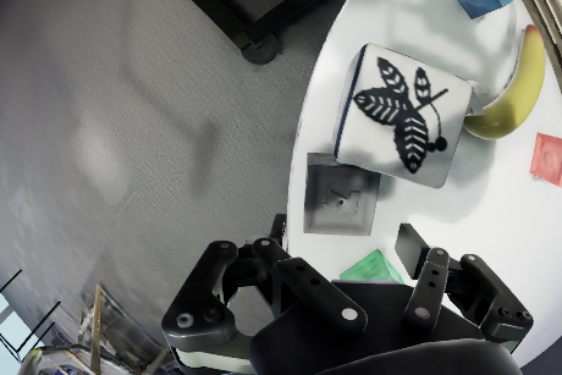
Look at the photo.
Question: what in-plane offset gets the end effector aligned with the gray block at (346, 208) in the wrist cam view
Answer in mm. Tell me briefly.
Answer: 5mm to the right and 5mm up, roughly.

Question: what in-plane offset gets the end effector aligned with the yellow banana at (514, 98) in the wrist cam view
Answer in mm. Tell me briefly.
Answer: 179mm to the right and 114mm up, roughly.

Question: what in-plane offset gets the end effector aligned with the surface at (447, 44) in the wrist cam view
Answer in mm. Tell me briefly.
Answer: 112mm to the right and 156mm up, roughly.

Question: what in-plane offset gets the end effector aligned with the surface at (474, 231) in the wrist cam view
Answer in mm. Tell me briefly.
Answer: 181mm to the right and 43mm down, roughly.

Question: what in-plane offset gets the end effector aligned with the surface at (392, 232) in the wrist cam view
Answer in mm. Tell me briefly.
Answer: 68mm to the right and 43mm down, roughly.

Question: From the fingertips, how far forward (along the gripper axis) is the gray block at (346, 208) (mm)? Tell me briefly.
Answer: Close to 20mm.

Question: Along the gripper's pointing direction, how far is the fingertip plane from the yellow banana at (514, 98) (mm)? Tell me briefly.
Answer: Estimated 42mm.

